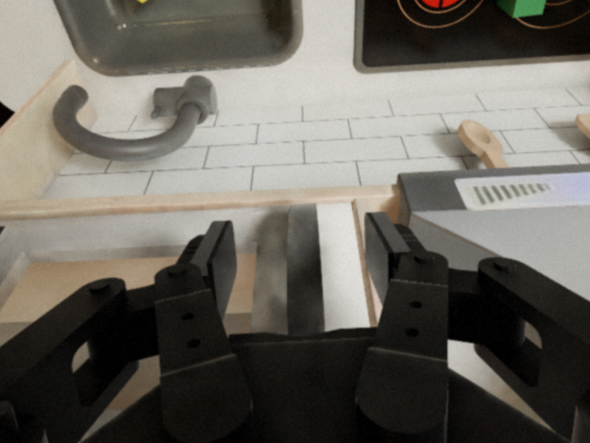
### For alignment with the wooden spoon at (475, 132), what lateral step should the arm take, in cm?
About 16.7 cm to the right, I think.

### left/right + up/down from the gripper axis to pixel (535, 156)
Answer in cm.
The in-plane displacement from the gripper axis to pixel (535, 156) amounts to 22.2 cm to the right and 1.8 cm down.

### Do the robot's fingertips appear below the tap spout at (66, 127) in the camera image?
Yes.

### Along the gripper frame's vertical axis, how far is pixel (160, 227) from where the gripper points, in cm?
The up/down offset of pixel (160, 227) from the tool axis, in the gripper's frame, is 1.7 cm down.

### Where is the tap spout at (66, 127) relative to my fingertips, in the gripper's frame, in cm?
It's 19.6 cm to the left, 1.2 cm up and 21.2 cm forward in the gripper's frame.

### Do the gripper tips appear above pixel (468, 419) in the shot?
Yes.

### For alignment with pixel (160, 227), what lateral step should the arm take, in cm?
About 7.0 cm to the left, I think.

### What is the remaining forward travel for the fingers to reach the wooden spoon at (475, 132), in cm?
Roughly 24.5 cm ahead of the tips.

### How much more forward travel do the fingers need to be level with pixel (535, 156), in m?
Looks like 0.238 m.

